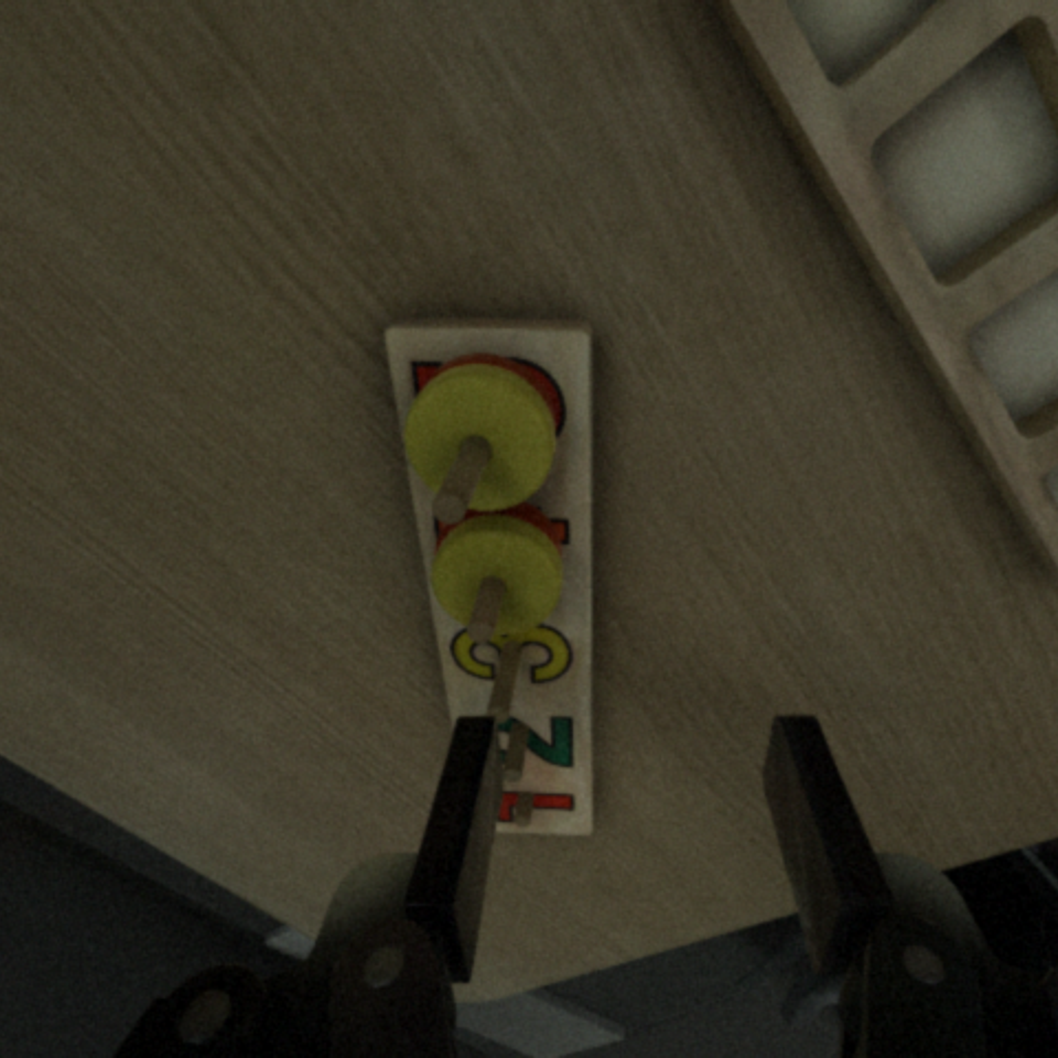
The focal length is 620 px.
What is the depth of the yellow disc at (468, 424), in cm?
14.6
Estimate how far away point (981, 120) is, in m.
0.139
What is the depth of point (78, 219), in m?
0.160
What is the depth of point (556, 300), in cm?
16.6
